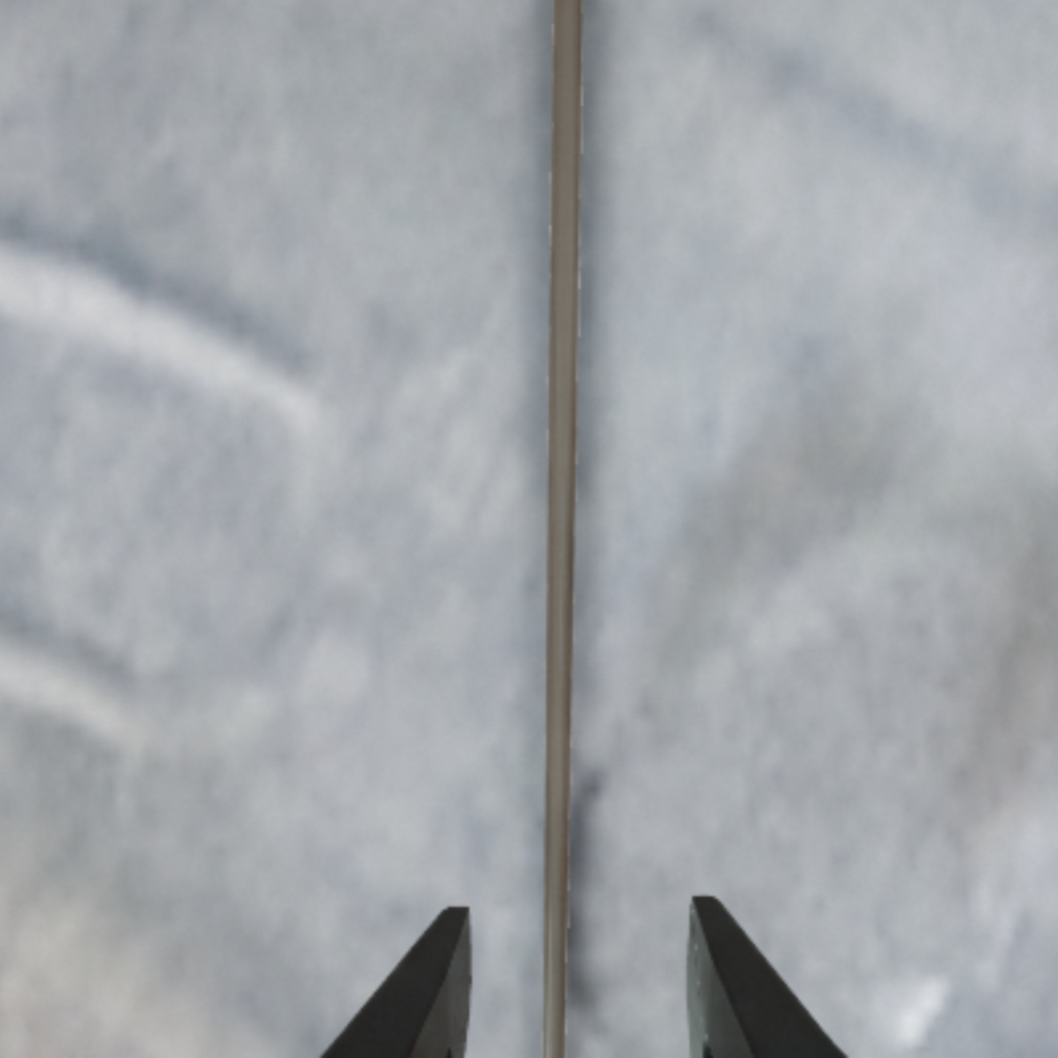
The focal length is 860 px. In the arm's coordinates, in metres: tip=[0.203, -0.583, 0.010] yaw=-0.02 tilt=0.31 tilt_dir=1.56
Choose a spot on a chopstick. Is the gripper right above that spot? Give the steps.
Chopstick: at (558, 255)
Spot straight below the gripper: (582, 789)
Error right in the image ≈ -0.007 m
Error up in the image ≈ 0.101 m
Image right, in the arm's axes = (cos(yaw), sin(yaw)) = (cos(-0.02), sin(-0.02)) = (1.000, -0.020)
Image up, in the arm's axes = (-sin(yaw), cos(yaw)) = (0.020, 1.000)
Move = error right · image right + error up · image up = -0.007 · (1.000, -0.020) + 0.101 · (0.020, 1.000) = (-0.005, 0.101) m
Target = tip + move = (0.203, -0.583) + (-0.005, 0.101) = (0.198, -0.482) m
Distance to move = √((-0.005)² + 0.101²) = 0.101 m
Lined up (within 0.02 m)? 0.101 ≥ 0.02, so no
